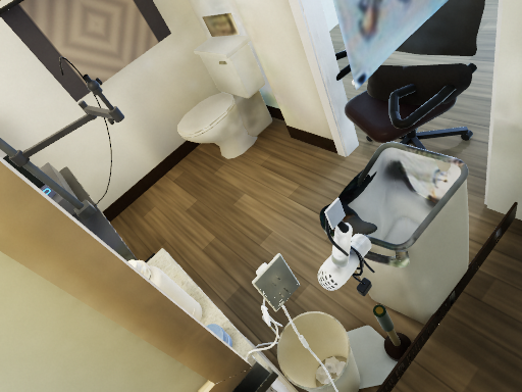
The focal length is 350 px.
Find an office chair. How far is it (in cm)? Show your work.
Position in the image: (398, 94)
Opposite edges: (344, 106), (453, 106)
Apparent span = 453 - 344 = 109 px
Actual span: about 54.5 cm
Depth = focal length * actual span / apparent span = 350 * 54.5 / 109 = 175.0 cm
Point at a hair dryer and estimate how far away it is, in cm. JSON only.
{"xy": [330, 273], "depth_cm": 78.7}
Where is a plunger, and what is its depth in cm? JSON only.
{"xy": [393, 341], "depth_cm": 135.9}
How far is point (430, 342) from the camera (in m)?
1.418
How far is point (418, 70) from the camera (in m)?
1.603
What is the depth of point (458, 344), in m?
1.377
